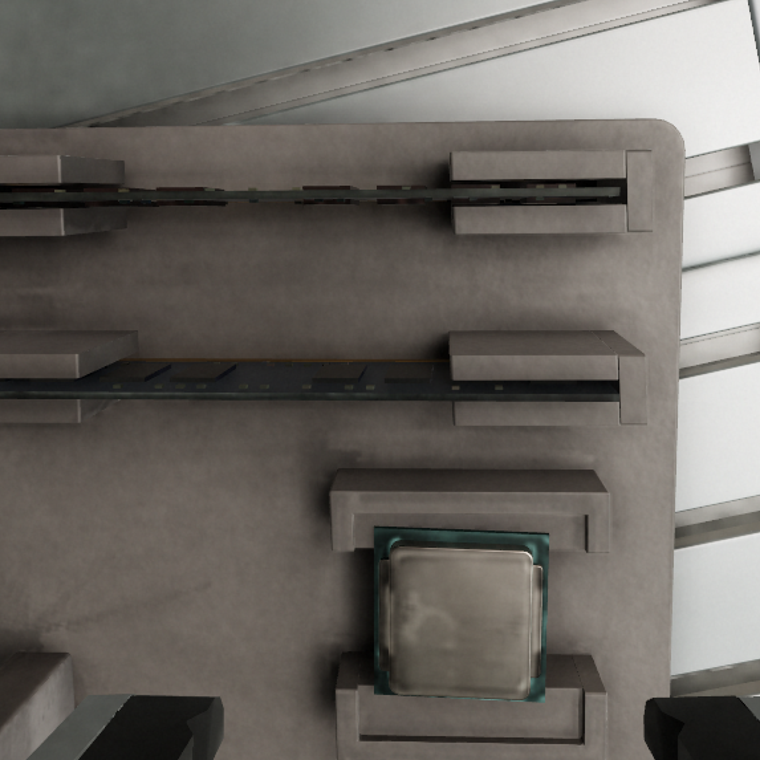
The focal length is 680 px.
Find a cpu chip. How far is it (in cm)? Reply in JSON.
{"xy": [483, 596], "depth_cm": 14.0}
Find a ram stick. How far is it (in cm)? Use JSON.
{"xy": [385, 194], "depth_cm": 11.8}
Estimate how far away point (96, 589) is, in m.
0.16
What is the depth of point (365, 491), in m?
0.14
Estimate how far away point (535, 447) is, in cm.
15.3
